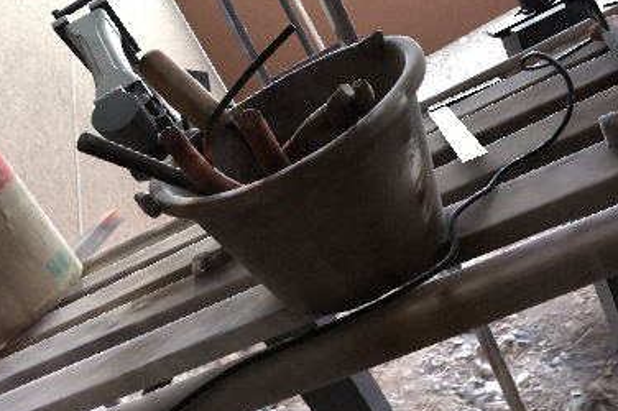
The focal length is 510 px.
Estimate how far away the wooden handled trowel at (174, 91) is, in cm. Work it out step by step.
Actual span ≈ 3.6 cm
Edges: (165, 101), (190, 75)
Span in the image = sqrt((190 - 165)^2 + (101 - 75)^2) = 36 px
Depth = focal length * actual span / span in the image = 510 * 3.6 / 36 = 51.0 cm
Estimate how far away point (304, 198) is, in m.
0.327
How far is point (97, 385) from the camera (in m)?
0.506
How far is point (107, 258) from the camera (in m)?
0.920
